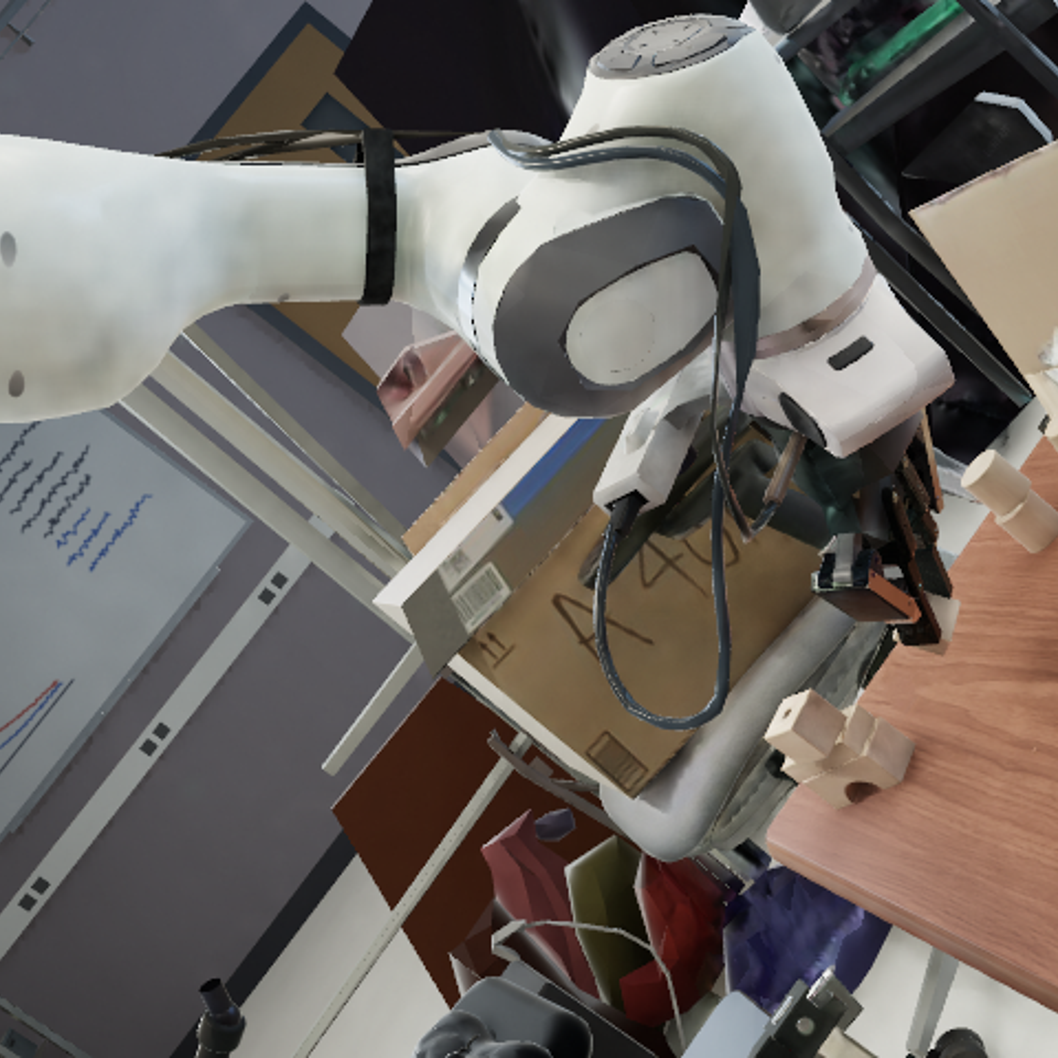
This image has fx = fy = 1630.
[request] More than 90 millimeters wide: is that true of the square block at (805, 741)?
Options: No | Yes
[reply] No
